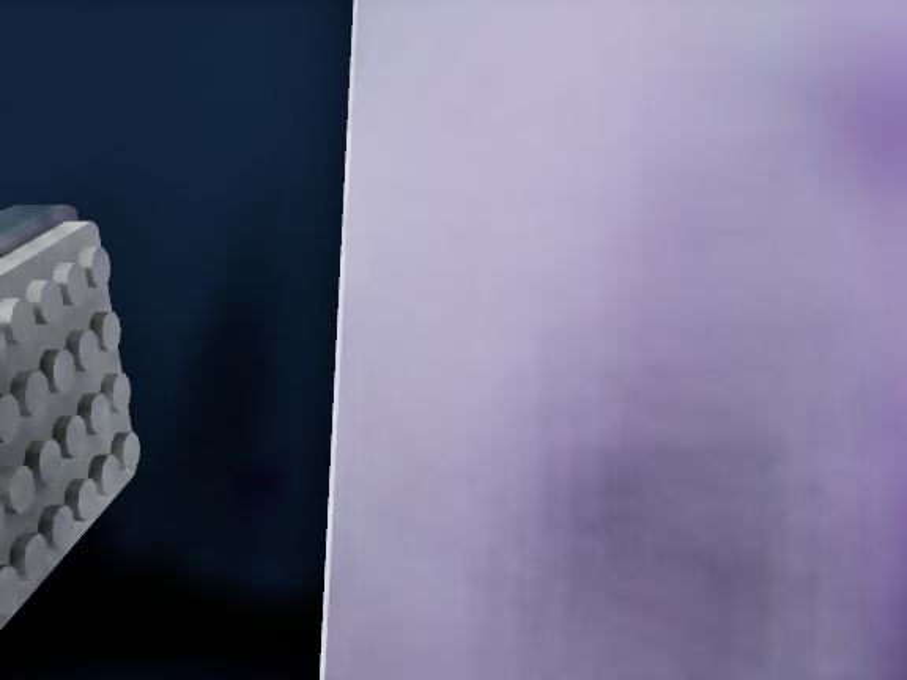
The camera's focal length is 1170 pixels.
TCP line-up move for pixel 62,614 - 2.3 in to the left, 1.5 in down
fingertip distance (pixel 814,8) - 1.7 in
pixel 62,614 depth - 4.9 in
